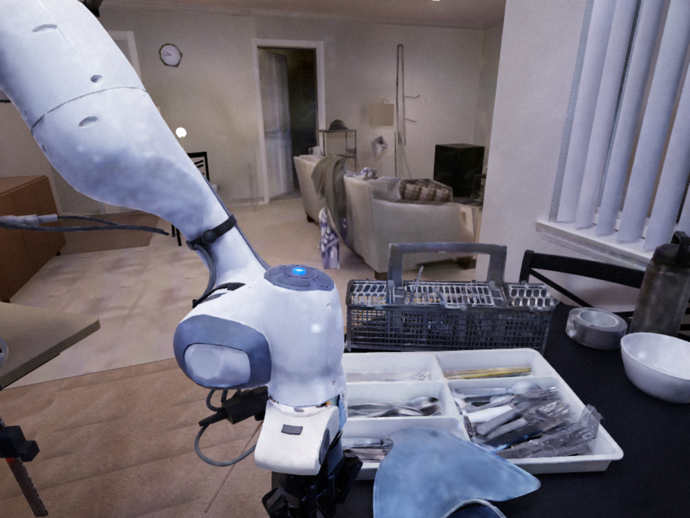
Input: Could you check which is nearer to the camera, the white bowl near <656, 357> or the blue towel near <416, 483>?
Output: blue towel
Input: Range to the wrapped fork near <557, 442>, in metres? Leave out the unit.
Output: 0.620
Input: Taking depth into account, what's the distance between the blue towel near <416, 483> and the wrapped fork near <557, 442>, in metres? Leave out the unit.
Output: 0.256
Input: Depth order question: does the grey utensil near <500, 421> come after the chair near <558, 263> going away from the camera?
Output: nope
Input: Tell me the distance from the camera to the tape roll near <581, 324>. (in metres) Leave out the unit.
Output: 0.934
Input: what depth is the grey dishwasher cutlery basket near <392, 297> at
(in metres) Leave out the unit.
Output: 0.929
